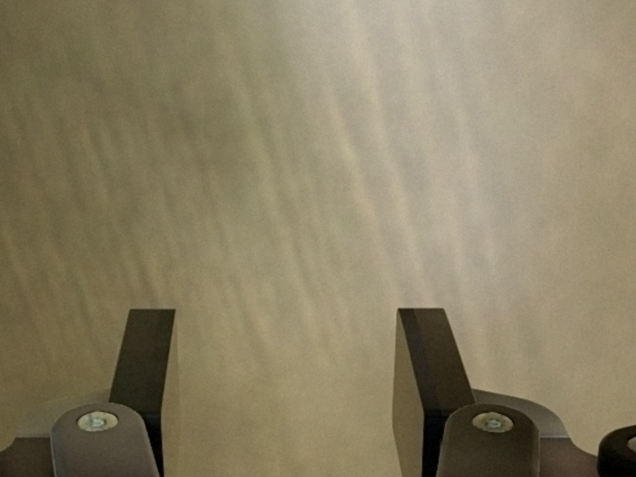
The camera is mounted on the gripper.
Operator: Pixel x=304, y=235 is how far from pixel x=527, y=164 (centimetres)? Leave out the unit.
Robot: 5.3
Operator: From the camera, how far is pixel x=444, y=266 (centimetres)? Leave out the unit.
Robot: 29.8
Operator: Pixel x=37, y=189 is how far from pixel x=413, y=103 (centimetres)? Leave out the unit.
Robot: 8.4
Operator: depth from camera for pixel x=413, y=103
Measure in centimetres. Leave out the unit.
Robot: 27.7
